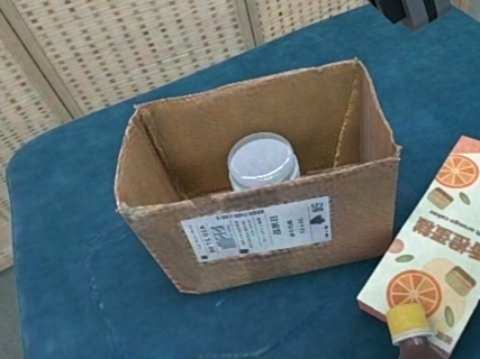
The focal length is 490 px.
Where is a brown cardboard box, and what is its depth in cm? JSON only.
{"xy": [340, 191], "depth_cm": 40.5}
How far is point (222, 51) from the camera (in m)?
1.24
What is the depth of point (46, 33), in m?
1.08
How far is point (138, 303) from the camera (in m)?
0.51
